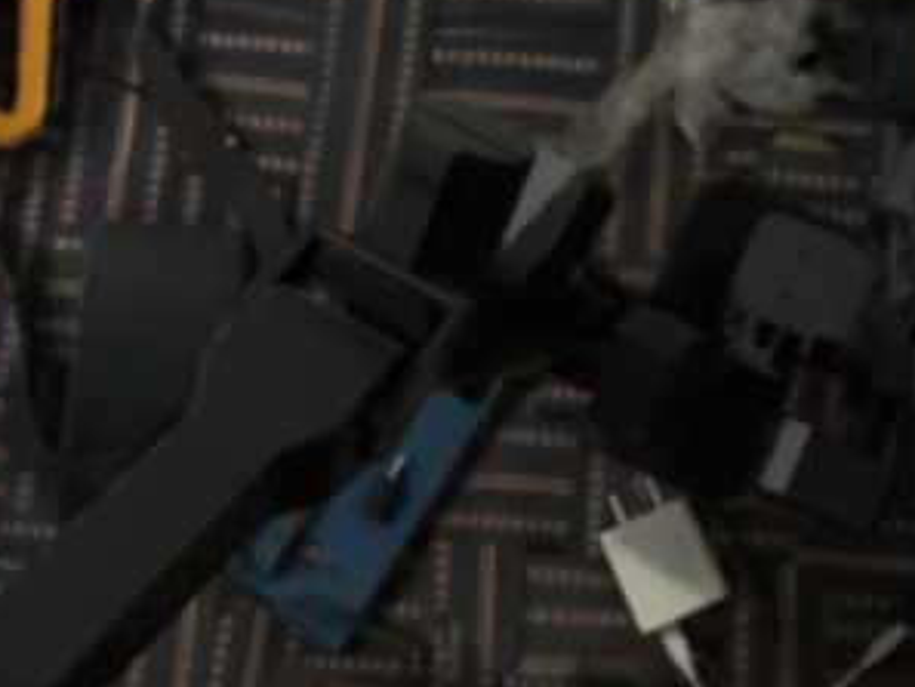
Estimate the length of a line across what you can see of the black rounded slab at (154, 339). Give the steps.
Actual span ≈ 11.8 cm
Endpoints: (142, 442), (169, 225)
Apparent span = √((169 − 142)² + (442 − 225)²) = 219 px
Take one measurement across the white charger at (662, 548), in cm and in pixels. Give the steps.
Actual span ≈ 4.8 cm
Endpoints: (613, 571), (698, 532)
Apparent span = √((698 − 613)² + (571 − 532)²) = 94 px
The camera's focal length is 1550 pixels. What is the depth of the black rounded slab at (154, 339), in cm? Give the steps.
Distance from the camera = focal length × actual span / apparent span = 1550 × 11.8 / 219 = 83.5 cm
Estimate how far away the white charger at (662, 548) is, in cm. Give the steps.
Distance from the camera = focal length × actual span / apparent span = 1550 × 4.8 / 94 = 79.1 cm
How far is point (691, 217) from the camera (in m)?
0.822
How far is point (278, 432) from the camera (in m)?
0.560
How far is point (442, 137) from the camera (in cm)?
61.1
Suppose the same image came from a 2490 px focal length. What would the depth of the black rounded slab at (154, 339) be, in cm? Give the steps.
Distance from the camera = focal length × actual span / apparent span = 2490 × 11.8 / 219 = 134.2 cm
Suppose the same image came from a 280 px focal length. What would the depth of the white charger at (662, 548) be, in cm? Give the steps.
Distance from the camera = focal length × actual span / apparent span = 280 × 4.8 / 94 = 14.3 cm
